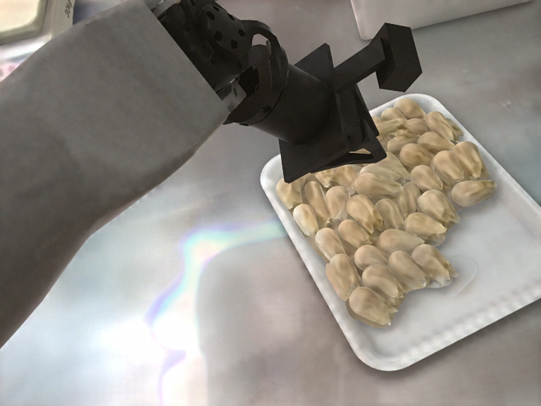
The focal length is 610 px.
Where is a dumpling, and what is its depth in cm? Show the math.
Location: (409, 275)
Edge pixels: (391, 255), (421, 288)
Size in pixels = sqrt((421 - 391)^2 + (288 - 255)^2) = 45 px
Actual size: about 4.6 cm
Depth = focal length * actual size / size in pixels = 610 * 4.6 / 45 = 62.4 cm
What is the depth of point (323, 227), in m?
0.696
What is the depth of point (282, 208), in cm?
72.6
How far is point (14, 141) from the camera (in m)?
0.264
